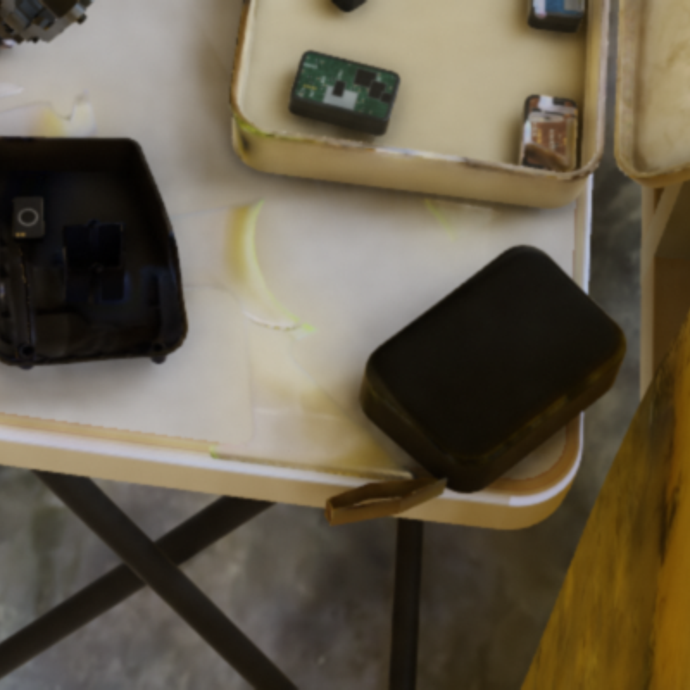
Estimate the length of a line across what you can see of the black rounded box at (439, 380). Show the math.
True span ≈ 8.6 cm
Endpoints: (400, 329), (508, 469)
Apparent span = √((508 − 400)² + (469 − 329)²) = 177 px
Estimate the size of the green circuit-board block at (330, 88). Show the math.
True span ≈ 5.5 cm
Endpoints: (293, 79), (394, 106)
Apparent span = √((394 − 293)² + (106 − 79)²) = 105 px
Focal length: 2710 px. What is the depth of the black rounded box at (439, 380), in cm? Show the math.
Distance = focal length × true span ÷ apparent span = 2710 × 8.6 ÷ 177 = 131.7 cm
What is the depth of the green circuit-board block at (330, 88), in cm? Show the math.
Distance = focal length × true span ÷ apparent span = 2710 × 5.5 ÷ 105 = 142.0 cm
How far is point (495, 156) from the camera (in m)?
1.42
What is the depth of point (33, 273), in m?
1.36
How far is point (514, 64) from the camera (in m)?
1.45
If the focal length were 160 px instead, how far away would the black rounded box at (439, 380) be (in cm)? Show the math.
Distance = focal length × true span ÷ apparent span = 160 × 8.6 ÷ 177 = 7.8 cm
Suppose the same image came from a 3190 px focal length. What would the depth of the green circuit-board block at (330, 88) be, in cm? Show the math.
Distance = focal length × true span ÷ apparent span = 3190 × 5.5 ÷ 105 = 167.1 cm
